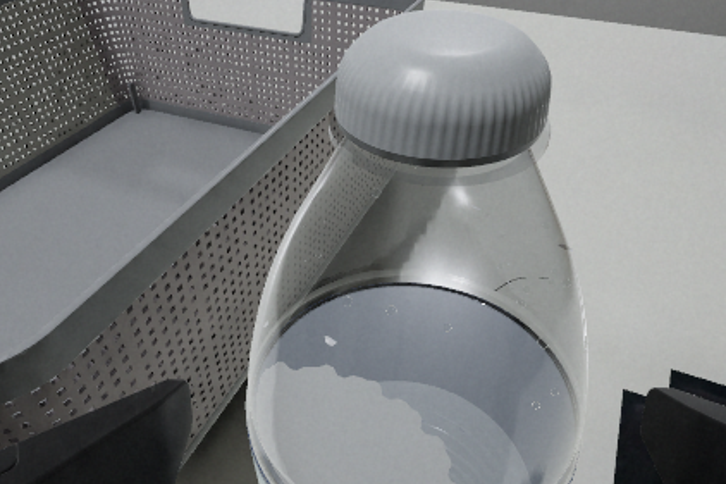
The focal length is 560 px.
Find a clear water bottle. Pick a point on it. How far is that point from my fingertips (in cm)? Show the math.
Where the fingertips would meet: pixel (414, 410), depth ≈ 10.8 cm
Clear water bottle: pixel (413, 460), depth ≈ 7.7 cm
Ahead = object depth - fingertip depth = 7.7 - 10.8 = -3.1 cm
Right of the fingertips ≈ -0.4 cm
Down from the fingertips ≈ 0.0 cm
Distance = √(ahead² + right² + down²) = √((-3.1)² + (-0.4)² + 0.0²) = 3.1 cm
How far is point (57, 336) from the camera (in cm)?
14.4
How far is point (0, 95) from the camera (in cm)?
39.9
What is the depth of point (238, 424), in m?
0.27
